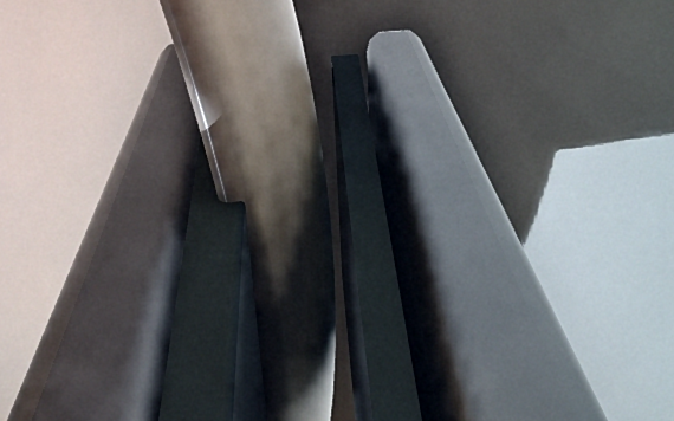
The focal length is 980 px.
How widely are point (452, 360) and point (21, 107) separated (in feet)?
0.260

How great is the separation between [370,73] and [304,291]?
1.8cm

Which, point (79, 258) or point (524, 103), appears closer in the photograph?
point (79, 258)

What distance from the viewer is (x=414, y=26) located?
89mm

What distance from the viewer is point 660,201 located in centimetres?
8.4

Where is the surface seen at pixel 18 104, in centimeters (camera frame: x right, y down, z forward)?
(-3.5, -1.2, 10.8)

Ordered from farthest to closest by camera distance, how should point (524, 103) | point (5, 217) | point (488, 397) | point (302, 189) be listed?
point (5, 217)
point (524, 103)
point (302, 189)
point (488, 397)

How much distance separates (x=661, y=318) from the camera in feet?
0.295

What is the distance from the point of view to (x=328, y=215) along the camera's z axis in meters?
0.068

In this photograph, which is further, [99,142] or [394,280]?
[99,142]

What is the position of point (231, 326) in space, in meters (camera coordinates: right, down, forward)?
(-0.005, 0.005, 0.045)

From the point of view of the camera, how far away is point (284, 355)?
61 millimetres

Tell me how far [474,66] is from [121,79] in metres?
0.034

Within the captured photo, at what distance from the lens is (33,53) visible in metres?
0.102

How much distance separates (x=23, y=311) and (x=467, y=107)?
0.071m

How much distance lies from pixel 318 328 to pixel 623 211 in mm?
34

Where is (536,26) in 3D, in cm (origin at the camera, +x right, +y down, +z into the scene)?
(1.7, -1.5, 8.2)

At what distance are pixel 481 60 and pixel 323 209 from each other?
0.028 meters

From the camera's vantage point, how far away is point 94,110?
0.331 ft

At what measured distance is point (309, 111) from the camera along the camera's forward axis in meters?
0.063

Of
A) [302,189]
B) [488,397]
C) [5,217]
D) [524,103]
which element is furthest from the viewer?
[5,217]

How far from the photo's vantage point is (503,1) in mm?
83

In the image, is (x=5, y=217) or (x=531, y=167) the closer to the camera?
(x=531, y=167)
